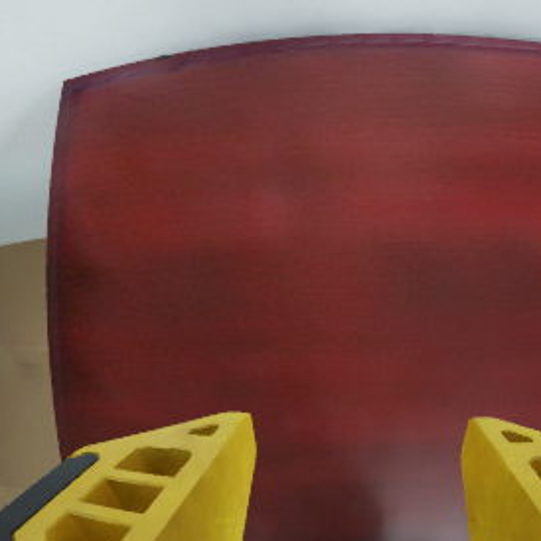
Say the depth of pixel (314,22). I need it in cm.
Relative to the camera, pixel (314,22) sits at a depth of 37.2 cm.
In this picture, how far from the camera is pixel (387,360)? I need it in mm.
Looking through the camera, pixel (387,360) is about 347 mm away.
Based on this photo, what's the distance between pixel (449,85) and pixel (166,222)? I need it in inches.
Between pixel (449,85) and pixel (166,222), the distance is 10.8 in.
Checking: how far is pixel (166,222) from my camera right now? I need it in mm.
From where the picture was taken, pixel (166,222) is about 393 mm away.
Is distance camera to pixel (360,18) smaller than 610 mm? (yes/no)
Yes
